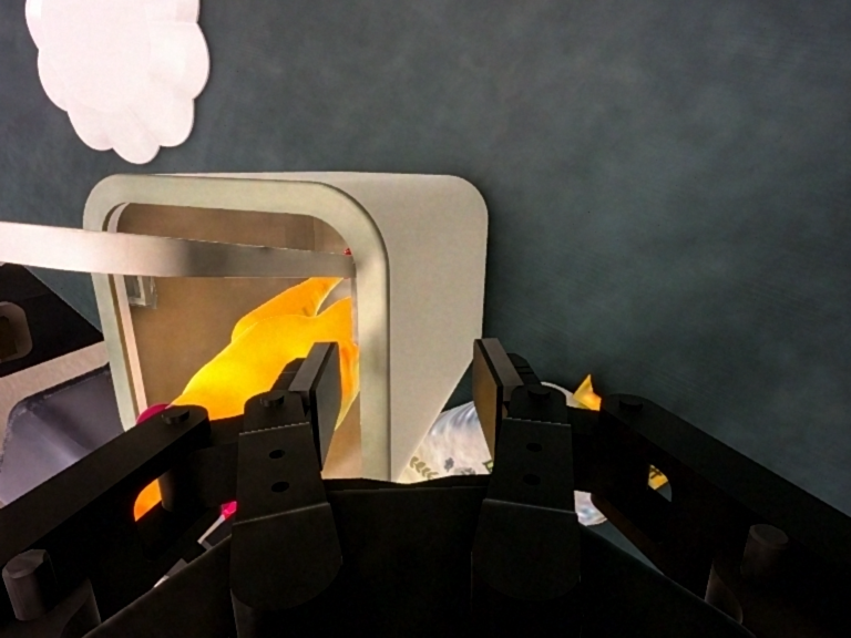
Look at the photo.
How far laterally do the gripper fingers have to travel to be aligned with pixel (418, 475)?
Around 7 millimeters to the right.
To center the gripper on pixel (439, 362), go left or right?
Looks like right.
How far ahead, along the approach direction, is pixel (439, 362) from the gripper fingers?
81 millimeters in the pointing direction.
Follow the gripper's pointing line: does it get within 44 millimeters of pixel (438, 341)? (Y/N)
Y
Determine the axial distance between the fingertips and pixel (438, 341).
Around 78 millimeters forward.
